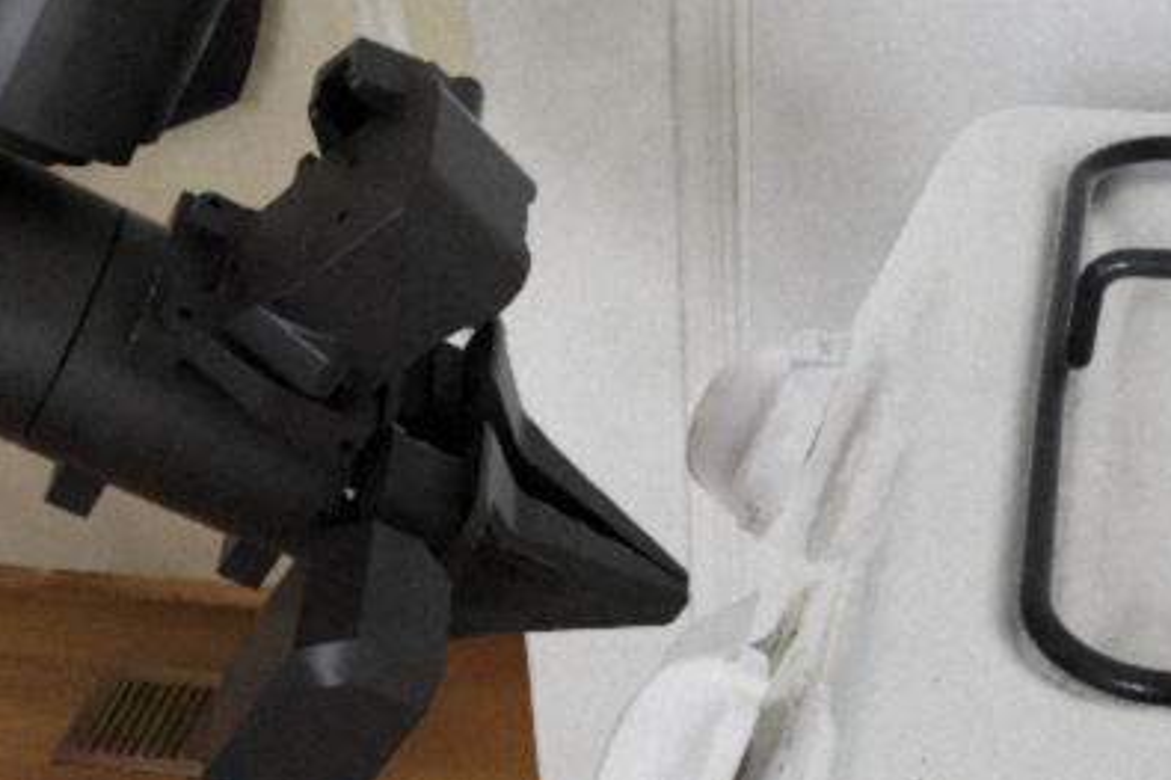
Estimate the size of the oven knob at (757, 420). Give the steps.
True span ≈ 5.4 cm
Edges: (717, 502), (803, 329)
Span in pixels = √((803 - 717)² + (502 - 329)²) = 193 px
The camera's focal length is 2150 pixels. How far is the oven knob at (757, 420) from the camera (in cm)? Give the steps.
Depth = focal length × true span / span in pixels = 2150 × 5.4 / 193 = 60.2 cm
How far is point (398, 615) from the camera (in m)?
0.413
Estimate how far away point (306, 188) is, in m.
0.456
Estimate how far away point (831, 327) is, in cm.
76.7
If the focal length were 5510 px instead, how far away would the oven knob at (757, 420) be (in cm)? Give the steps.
Depth = focal length × true span / span in pixels = 5510 × 5.4 / 193 = 154.2 cm
